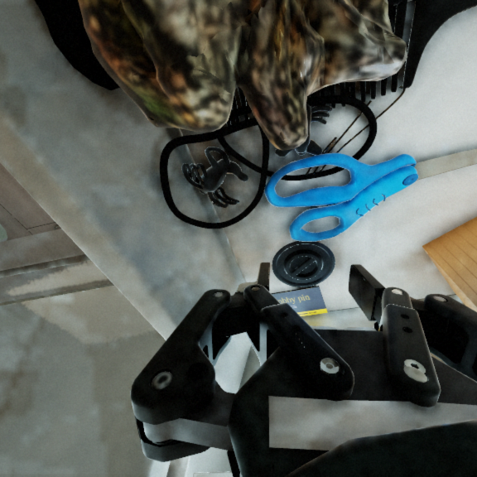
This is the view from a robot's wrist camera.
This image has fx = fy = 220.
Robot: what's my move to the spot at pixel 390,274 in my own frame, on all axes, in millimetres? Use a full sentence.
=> The arm brings its fingertips to the spot at pixel 390,274 by translating the gripper 73 millimetres to the right, 10 millimetres down and 18 millimetres forward.
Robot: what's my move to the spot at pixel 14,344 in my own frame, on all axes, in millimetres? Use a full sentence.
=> The arm brings its fingertips to the spot at pixel 14,344 by translating the gripper 301 millimetres to the left, 105 millimetres down and 43 millimetres forward.
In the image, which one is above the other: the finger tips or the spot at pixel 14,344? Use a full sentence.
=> In the image, the finger tips are above the spot at pixel 14,344.
